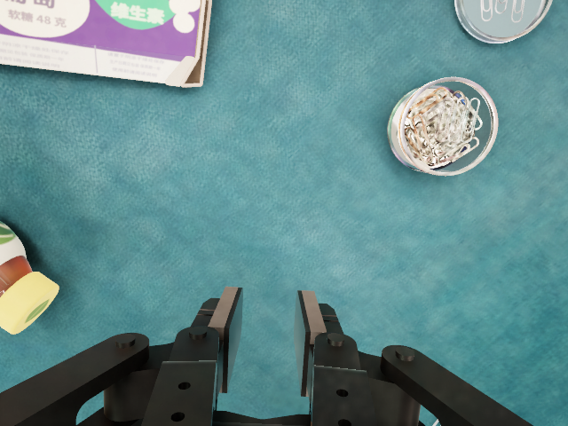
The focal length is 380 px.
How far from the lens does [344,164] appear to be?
0.27 metres

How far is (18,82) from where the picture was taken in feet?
0.87

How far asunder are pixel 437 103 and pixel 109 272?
263 mm

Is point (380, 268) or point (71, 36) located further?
point (380, 268)

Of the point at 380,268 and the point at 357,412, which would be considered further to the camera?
the point at 380,268

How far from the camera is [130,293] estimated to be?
29.2 cm

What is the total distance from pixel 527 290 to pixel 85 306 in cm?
33.8

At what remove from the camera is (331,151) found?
0.887 feet

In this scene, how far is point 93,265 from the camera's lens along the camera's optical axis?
288 mm

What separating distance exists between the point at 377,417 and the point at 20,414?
8.3 centimetres

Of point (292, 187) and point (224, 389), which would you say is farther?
point (292, 187)

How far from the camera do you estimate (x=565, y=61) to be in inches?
10.14

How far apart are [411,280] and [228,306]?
196mm

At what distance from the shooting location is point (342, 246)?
0.929 ft

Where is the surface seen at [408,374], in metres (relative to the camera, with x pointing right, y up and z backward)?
(0.031, -0.040, -0.095)

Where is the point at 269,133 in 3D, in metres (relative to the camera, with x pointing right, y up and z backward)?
(-0.010, 0.056, -0.269)

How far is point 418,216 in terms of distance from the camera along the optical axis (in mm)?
278
